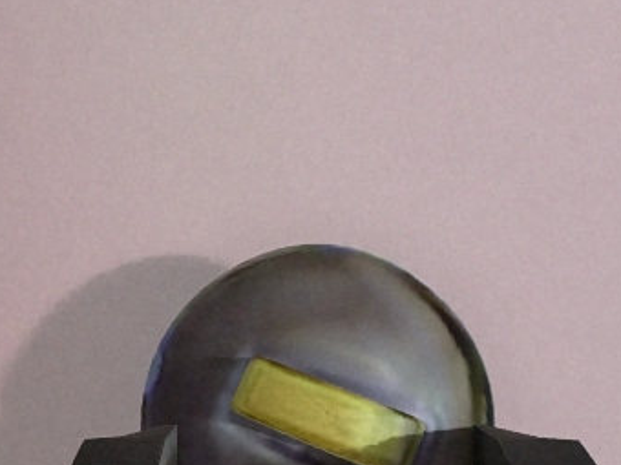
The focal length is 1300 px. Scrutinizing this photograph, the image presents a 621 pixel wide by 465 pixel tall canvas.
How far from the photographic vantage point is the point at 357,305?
8.77 inches

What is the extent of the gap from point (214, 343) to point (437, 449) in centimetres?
4.2

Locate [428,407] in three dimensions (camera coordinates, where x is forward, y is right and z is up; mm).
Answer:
(218, 20, -29)

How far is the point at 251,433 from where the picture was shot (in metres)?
0.21

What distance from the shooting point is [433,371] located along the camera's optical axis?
0.725 feet

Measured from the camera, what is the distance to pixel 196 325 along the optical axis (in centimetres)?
22.9

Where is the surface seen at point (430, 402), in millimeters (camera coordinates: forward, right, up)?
(218, 20, -28)

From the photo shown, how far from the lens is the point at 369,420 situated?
0.687ft

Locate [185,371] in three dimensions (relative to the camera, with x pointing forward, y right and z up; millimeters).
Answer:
(225, -22, -24)

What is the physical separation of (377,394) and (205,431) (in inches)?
1.18

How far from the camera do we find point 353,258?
0.23 metres

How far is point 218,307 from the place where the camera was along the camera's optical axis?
0.752 feet

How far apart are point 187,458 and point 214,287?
32 mm

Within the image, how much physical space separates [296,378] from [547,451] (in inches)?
1.66

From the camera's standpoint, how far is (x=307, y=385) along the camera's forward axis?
21.0cm

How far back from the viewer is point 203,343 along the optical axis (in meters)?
0.23
